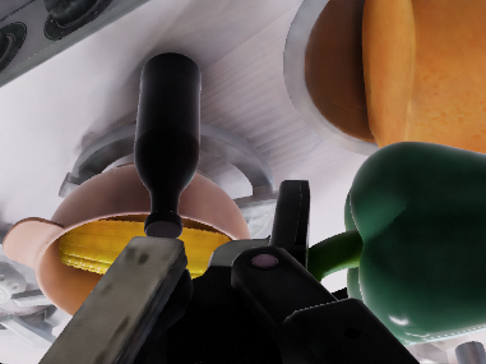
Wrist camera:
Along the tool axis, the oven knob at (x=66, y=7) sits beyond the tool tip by 21.6 centimeters.
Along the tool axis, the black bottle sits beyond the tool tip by 14.7 centimeters.
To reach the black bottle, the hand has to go left.
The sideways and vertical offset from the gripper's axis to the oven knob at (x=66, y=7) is 16.6 centimeters to the left and 1.6 centimeters up.
